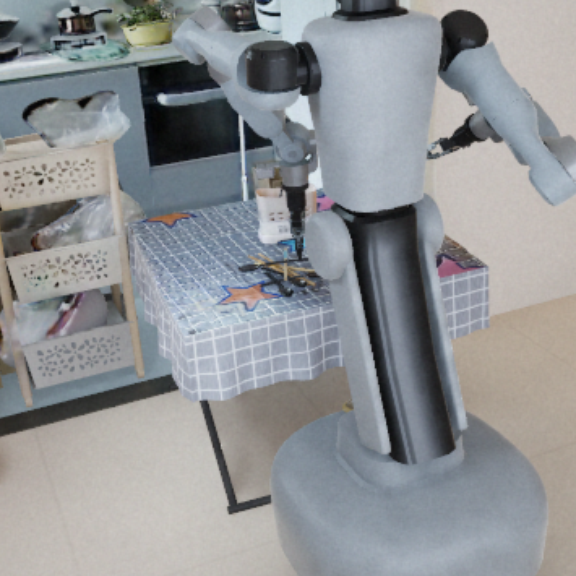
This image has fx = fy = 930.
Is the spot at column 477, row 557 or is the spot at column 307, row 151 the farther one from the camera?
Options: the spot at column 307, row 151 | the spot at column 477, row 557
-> the spot at column 307, row 151
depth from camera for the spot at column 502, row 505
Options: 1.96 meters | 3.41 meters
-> 1.96 meters
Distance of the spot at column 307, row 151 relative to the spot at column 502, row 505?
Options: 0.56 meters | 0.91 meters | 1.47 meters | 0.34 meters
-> 0.91 meters
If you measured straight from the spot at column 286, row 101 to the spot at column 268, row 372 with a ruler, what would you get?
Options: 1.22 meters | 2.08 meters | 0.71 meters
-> 0.71 meters
